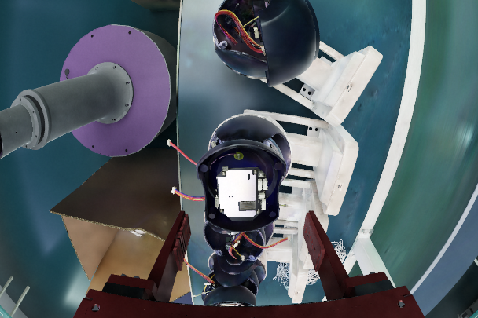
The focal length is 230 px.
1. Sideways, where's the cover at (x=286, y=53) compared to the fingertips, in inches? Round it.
The lateral offset of the cover at (x=286, y=53) from the gripper fingertips is 1 inch right.
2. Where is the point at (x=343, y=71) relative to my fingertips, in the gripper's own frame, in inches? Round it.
The hand-frame displacement from the fingertips to the point at (x=343, y=71) is 4 inches right, 5 inches up and 4 inches forward.
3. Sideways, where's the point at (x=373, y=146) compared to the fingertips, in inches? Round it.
The lateral offset of the point at (x=373, y=146) from the gripper fingertips is 11 inches right.
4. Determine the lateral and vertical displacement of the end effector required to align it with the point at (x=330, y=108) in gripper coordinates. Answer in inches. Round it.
The sideways and vertical offset from the gripper's axis to the point at (x=330, y=108) is 4 inches right and 3 inches up.
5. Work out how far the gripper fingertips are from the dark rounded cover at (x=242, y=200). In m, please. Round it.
The dark rounded cover at (x=242, y=200) is located 0.07 metres from the end effector's fingertips.
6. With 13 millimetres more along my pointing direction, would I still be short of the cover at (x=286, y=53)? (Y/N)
Y.
